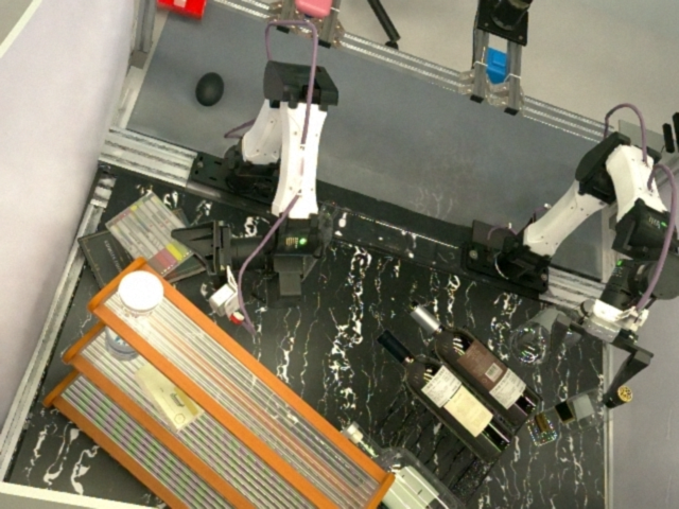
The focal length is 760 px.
(1) What's the as-the-crow-flies distance from the dark wine bottle at 484,424 to the orange wooden shelf at 260,415, in m? Leave out the unit.
Solution: 0.43
(2) Can you tell how far pixel 655,207 is from the camera, in m? Leave out the unit.
Solution: 1.18
(3) How far into the scene is the orange wooden shelf at 260,415, counting from the camera, in m? Leave out the unit.
Solution: 1.09
(4) Need depth of the dark wine bottle at 484,424 from the camera. Give it in m. Leave out the unit.
Solution: 1.31
